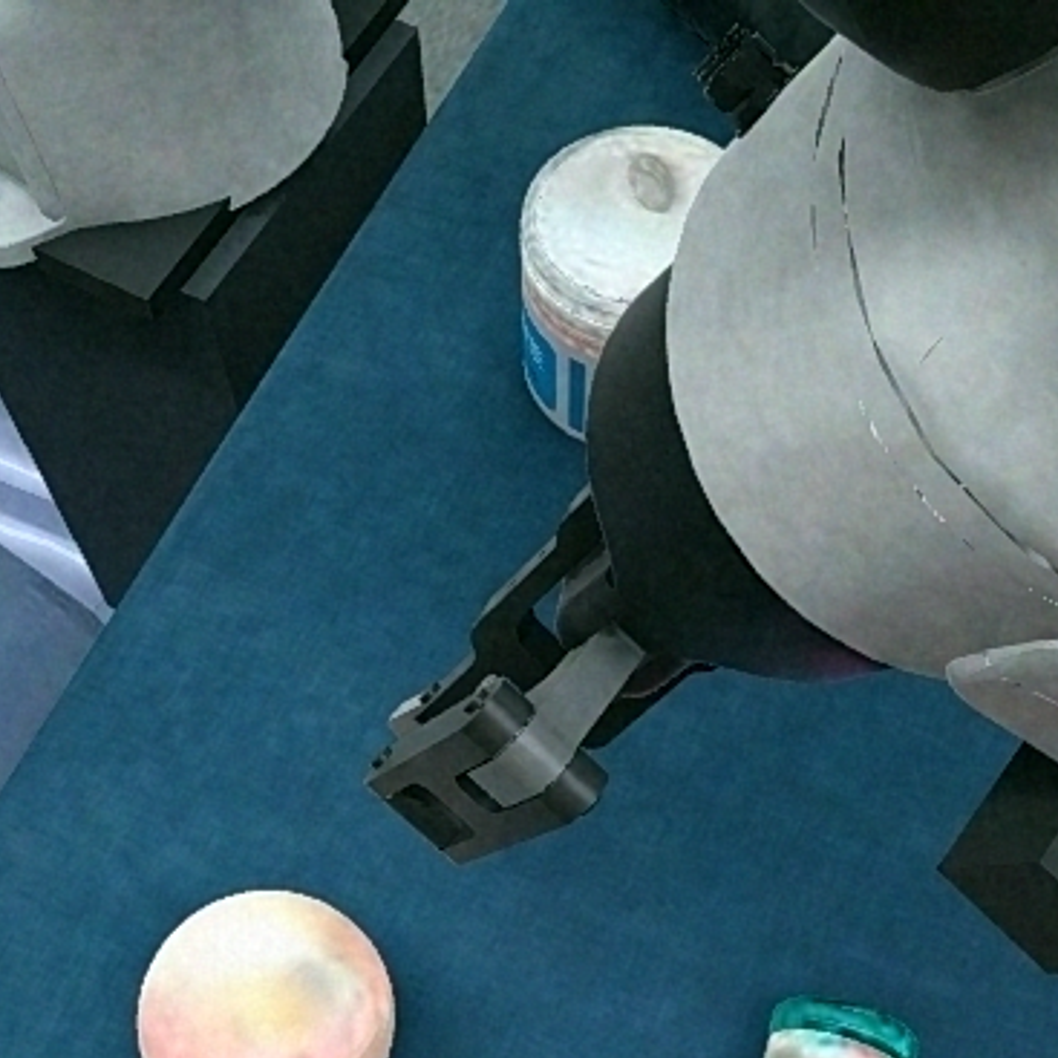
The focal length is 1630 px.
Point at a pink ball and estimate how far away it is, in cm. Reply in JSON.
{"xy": [255, 978], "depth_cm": 38.1}
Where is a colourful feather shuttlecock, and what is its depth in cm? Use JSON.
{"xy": [817, 1050], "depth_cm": 39.7}
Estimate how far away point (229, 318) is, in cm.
56.3
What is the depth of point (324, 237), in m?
0.60
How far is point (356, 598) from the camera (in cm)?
49.3
